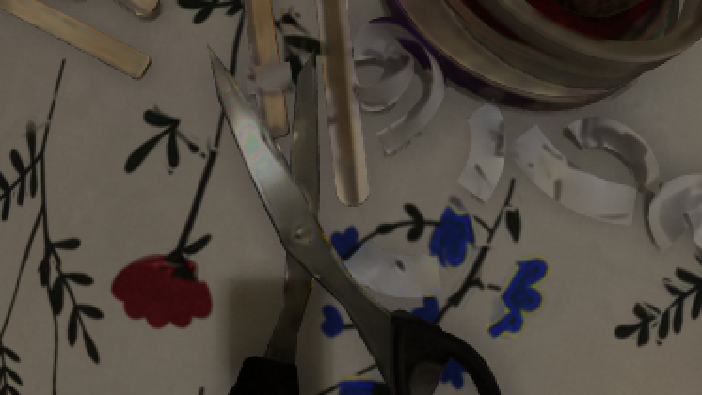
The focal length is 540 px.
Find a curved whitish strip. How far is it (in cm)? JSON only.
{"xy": [478, 175], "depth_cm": 14.7}
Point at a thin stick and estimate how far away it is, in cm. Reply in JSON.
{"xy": [339, 113], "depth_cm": 14.8}
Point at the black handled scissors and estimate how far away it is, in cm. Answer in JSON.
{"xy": [296, 200], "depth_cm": 14.7}
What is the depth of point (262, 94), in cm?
14.7
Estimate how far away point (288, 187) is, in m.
0.147
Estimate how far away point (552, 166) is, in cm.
14.5
